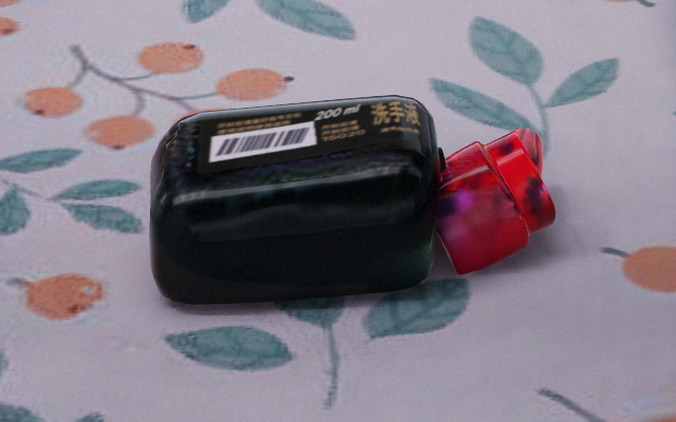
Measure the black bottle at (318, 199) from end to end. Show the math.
True span ≈ 7.7 cm
Edges: (150, 213), (439, 189)
Apparent span = √((439 − 150)² + (213 − 189)²) = 290 px
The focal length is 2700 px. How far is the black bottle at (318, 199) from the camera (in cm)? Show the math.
Depth = focal length × true span / apparent span = 2700 × 7.7 / 290 = 71.7 cm
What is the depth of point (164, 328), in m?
0.721
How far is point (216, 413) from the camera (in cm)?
68.8
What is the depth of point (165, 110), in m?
0.823
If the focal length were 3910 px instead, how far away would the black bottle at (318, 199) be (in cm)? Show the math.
Depth = focal length × true span / apparent span = 3910 × 7.7 / 290 = 103.8 cm
